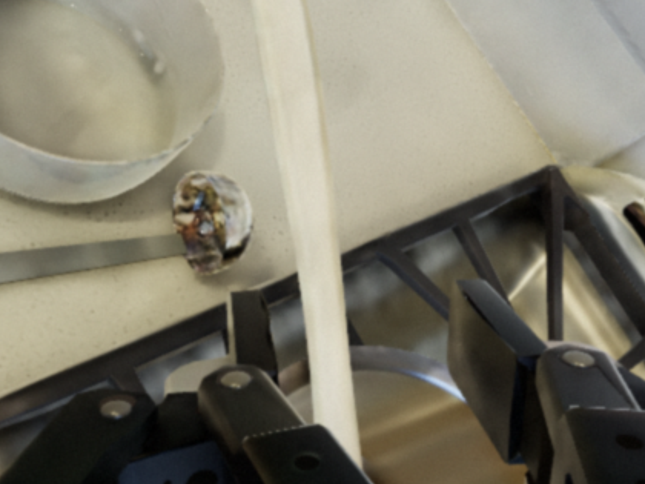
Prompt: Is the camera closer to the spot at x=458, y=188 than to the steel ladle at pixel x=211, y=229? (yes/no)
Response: No

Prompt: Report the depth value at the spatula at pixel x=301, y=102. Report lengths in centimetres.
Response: 26.3

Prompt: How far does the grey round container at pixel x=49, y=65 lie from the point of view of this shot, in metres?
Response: 0.467

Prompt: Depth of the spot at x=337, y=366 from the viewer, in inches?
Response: 11.3

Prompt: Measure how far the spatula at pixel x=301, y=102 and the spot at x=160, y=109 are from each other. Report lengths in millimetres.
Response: 254

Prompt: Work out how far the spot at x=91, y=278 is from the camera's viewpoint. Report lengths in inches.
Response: 16.7

